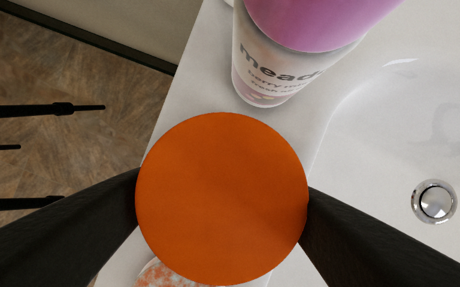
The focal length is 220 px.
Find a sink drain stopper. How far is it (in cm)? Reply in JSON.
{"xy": [435, 200], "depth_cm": 26.3}
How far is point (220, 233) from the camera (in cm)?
7.4
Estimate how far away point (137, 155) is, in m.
0.982
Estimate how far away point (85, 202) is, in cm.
6.3
